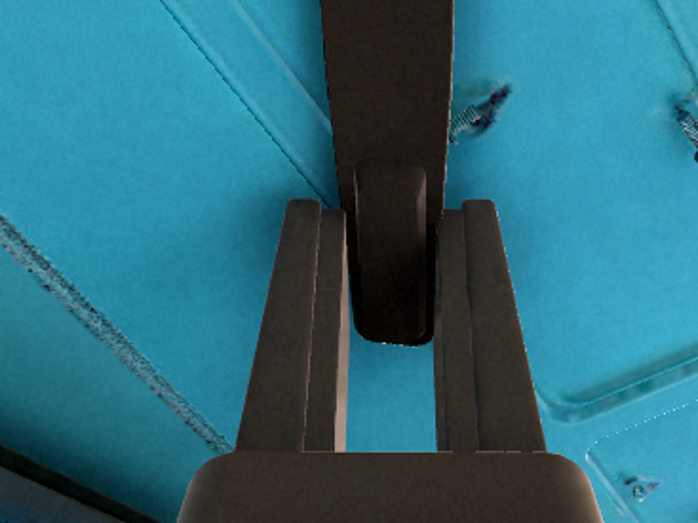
Which is further into the scene, pixel (63, 335) or pixel (364, 116)?
Answer: Pixel (63, 335) lies farther out.
Pixel (347, 134) is less than 6 centimetres from camera, true?
Answer: no
Camera-to-black tapered bar @ (400, 130) range?
Answer: 13.6 centimetres.
Depth to pixel (37, 183), please.
Answer: The camera is 15.1 centimetres from pixel (37, 183).
Which is nearer to the camera, would you say: pixel (666, 360) or pixel (297, 179)?
Answer: It's pixel (297, 179).
